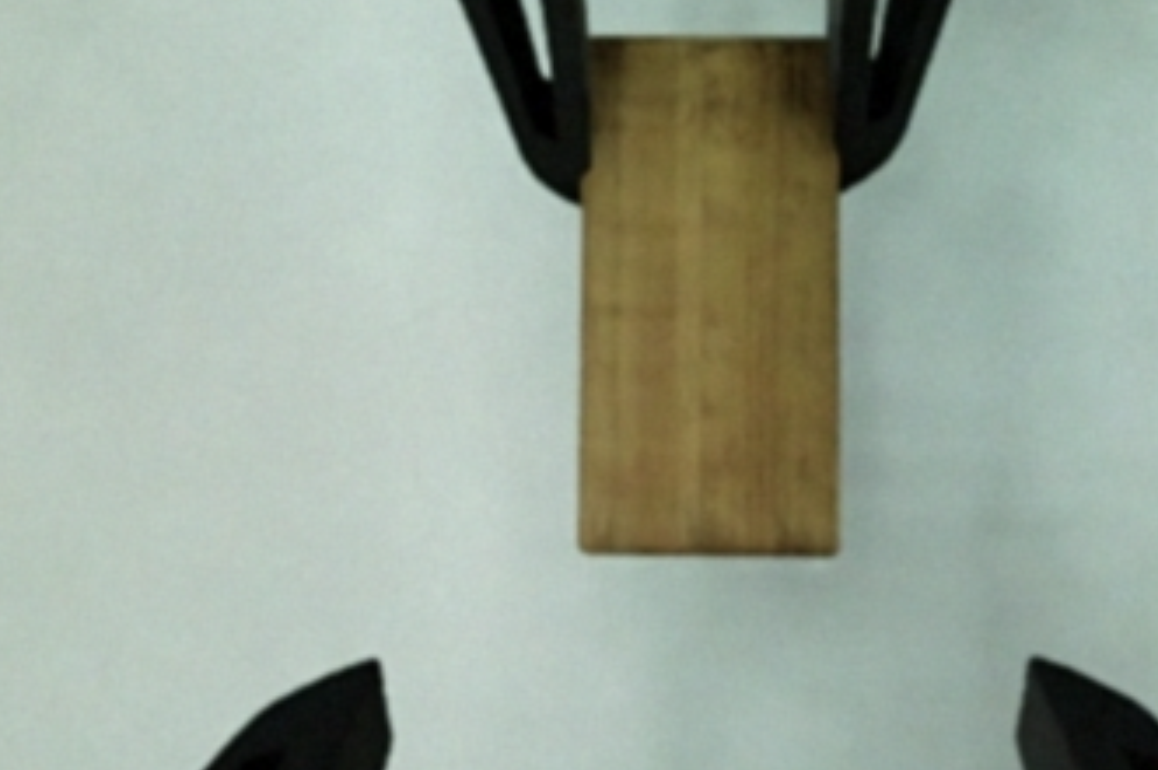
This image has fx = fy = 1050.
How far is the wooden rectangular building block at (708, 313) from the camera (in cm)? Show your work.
Real size ≈ 5.9 cm
Endpoints: (708, 35), (708, 555)
Apparent size = 555 - 35 = 520 px
Distance from the camera = focal length · real size / apparent size = 1050 · 5.9 / 520 = 11.9 cm
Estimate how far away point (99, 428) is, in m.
0.201
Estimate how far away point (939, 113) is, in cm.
20.6
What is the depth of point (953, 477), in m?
0.201
